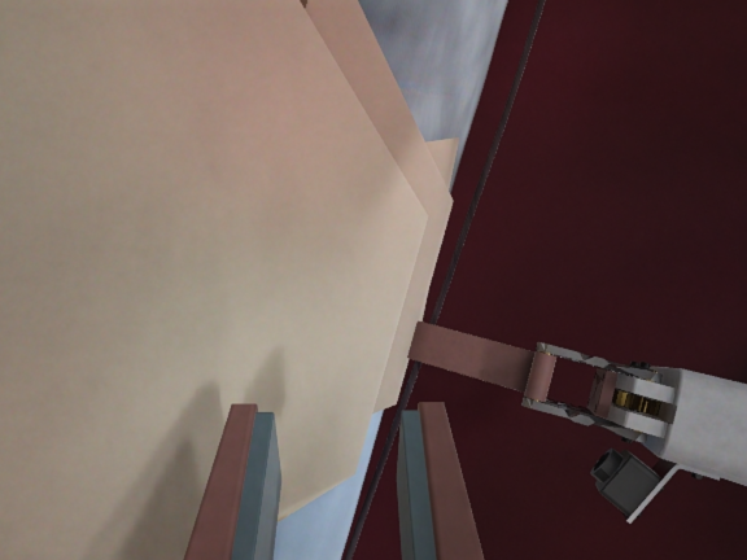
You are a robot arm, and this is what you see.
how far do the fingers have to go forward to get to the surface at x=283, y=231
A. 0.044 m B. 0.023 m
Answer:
A. 0.044 m
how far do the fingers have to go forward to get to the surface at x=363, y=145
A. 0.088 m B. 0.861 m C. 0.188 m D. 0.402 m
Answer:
A. 0.088 m
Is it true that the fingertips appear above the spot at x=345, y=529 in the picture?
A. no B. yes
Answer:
B. yes
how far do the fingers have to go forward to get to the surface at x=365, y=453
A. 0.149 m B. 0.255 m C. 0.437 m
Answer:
A. 0.149 m
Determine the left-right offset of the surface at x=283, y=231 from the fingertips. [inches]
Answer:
left: 0.5 in
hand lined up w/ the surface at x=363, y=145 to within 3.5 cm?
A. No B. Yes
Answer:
B. Yes
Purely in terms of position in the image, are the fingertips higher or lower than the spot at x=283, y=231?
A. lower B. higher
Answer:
A. lower
